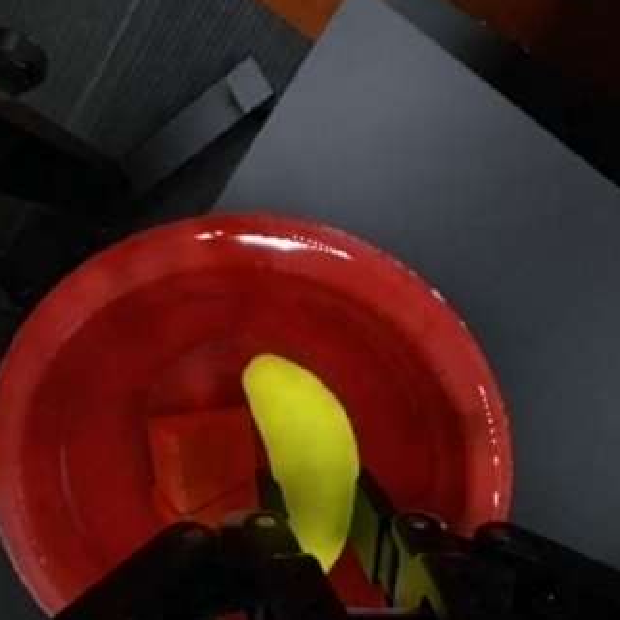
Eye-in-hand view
<question>In terms of distance to the camera, which is greater: the point at (473, 313) or the yellow banana at (308, 475)? Answer in a sentence.</question>
<answer>Of the two, the point at (473, 313) and the yellow banana at (308, 475), the farther is the point at (473, 313).</answer>
<question>Can you tell how far the point at (519, 334) is from the camera in millimeters? Answer in a sentence.</question>
<answer>As far as I can tell, the point at (519, 334) is 211mm from the camera.</answer>
<question>What depth does the camera see the point at (290, 164) at in millimeters? Answer in a sentence.</question>
<answer>The z-distance from the camera to the point at (290, 164) is 201mm.</answer>
